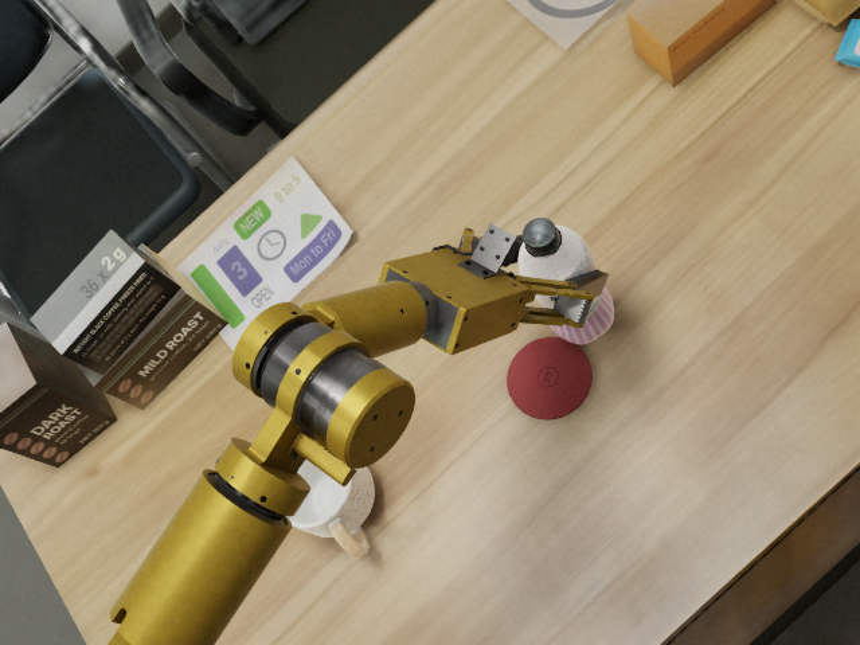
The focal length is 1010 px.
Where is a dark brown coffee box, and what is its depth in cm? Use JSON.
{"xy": [176, 319], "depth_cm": 116.0}
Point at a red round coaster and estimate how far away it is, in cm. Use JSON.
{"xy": [542, 374], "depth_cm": 107.6}
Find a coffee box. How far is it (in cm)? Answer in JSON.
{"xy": [70, 319], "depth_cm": 108.8}
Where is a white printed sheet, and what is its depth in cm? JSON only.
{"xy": [255, 270], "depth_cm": 124.3}
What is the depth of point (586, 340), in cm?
102.4
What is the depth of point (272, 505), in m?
0.609
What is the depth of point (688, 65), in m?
1.132
